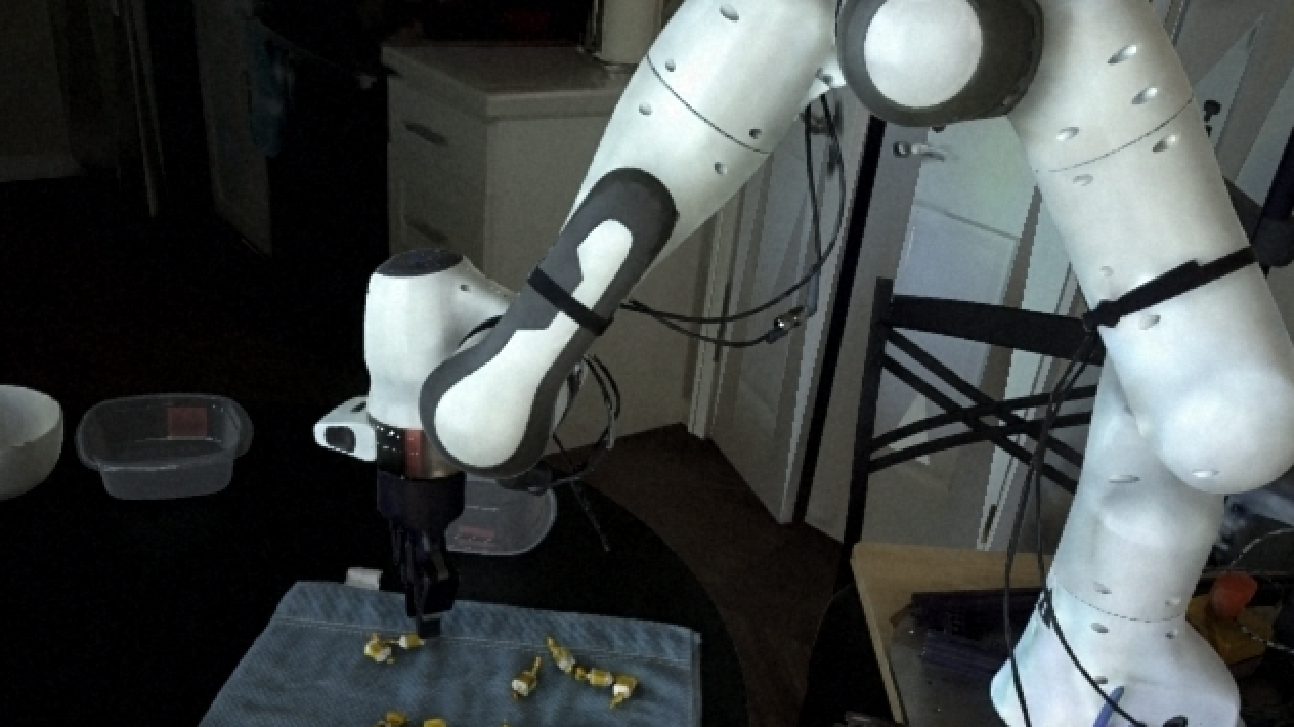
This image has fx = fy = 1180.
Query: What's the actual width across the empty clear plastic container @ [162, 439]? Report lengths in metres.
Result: ~0.18 m
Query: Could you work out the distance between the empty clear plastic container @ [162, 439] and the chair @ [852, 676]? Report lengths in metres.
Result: ~0.94 m
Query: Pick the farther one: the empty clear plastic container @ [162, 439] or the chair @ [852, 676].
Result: the chair
